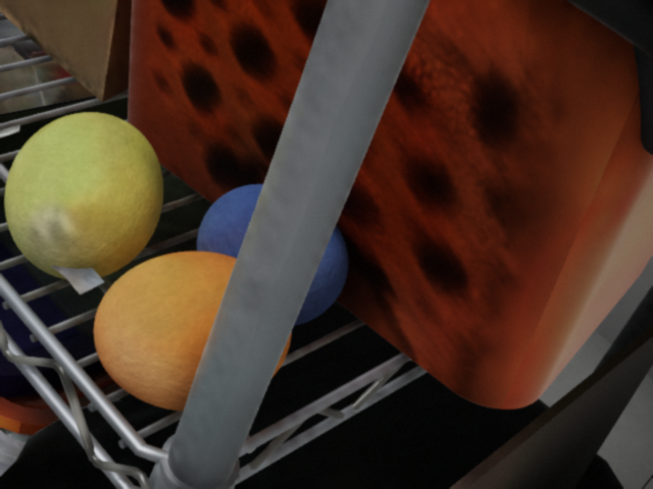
**farther from camera: the spot at (574, 86) than the yellow ball at (61, 172)?**
No.

**Depth to the spot at (59, 457), please. In centimeters, please. Number only.**
77.1

**Which sits closer to the camera, the spot at (302, 442) or the spot at (7, 251), in this frame?**
spot at (302, 442)

